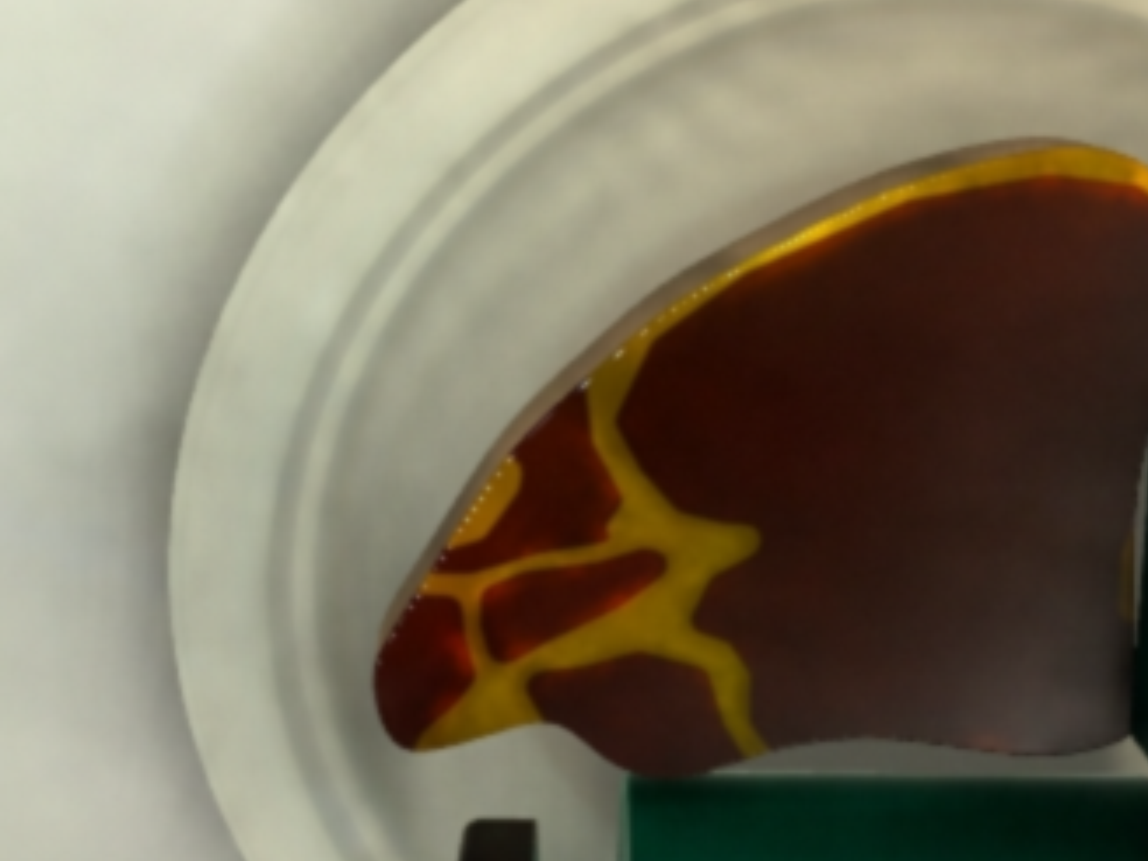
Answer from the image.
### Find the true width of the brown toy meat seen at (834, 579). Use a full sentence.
The physical width of the brown toy meat seen at (834, 579) comes out to 6.8 centimeters.

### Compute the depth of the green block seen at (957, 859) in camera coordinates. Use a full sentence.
Measured from the camera, the green block seen at (957, 859) is 16.1 centimeters away.

